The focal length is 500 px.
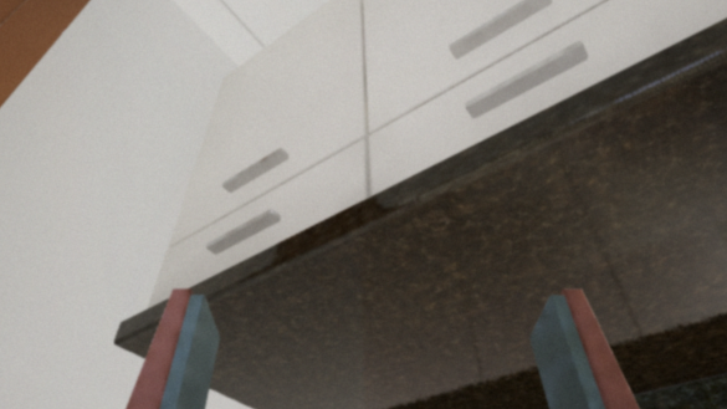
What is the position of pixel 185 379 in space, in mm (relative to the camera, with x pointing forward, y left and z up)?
(100, 36, -35)

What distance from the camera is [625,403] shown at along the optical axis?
96 millimetres

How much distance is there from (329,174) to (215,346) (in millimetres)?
610

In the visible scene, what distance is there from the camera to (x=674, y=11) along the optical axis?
20.49 inches

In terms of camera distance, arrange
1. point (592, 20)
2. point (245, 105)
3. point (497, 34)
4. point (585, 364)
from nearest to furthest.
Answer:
point (585, 364)
point (592, 20)
point (497, 34)
point (245, 105)

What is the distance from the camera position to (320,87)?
921 mm

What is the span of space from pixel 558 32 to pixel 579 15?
0.034 m

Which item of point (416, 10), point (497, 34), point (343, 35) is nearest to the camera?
point (497, 34)

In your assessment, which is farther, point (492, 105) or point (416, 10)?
point (416, 10)

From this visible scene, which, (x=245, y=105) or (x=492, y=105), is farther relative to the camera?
(x=245, y=105)

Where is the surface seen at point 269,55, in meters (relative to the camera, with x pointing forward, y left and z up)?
(1.198, 0.229, 0.361)

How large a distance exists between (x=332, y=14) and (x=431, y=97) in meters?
0.523

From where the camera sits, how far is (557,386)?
110 mm

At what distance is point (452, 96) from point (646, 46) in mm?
225

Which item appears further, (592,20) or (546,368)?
(592,20)

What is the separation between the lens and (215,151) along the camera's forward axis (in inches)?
41.13

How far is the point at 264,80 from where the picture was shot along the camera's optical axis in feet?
3.671

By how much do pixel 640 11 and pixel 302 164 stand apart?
48.9cm

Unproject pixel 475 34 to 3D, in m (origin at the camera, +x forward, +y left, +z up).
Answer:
(0.678, -0.151, 0.231)

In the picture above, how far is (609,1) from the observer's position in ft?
1.928

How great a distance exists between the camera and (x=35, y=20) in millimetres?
832

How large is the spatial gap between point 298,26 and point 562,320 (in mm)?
1188

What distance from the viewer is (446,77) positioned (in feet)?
2.279
